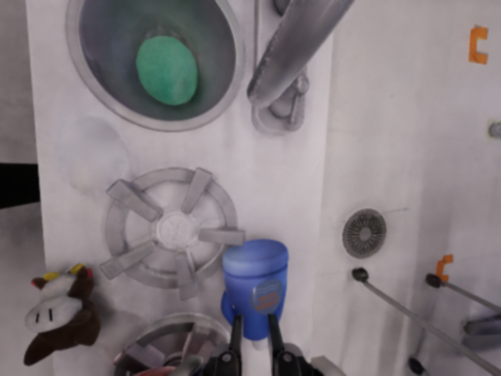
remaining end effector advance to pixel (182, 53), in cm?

Roughly 3.8 cm.

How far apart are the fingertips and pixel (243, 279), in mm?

Roughly 37 mm.

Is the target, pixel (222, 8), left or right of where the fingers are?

Left.

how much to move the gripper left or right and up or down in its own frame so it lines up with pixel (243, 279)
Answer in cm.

1.1 cm left, then 2.6 cm up.

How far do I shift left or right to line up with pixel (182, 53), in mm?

77 mm left.

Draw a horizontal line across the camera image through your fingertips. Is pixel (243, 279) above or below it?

Above.

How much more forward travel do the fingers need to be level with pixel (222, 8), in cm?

Roughly 3.0 cm.

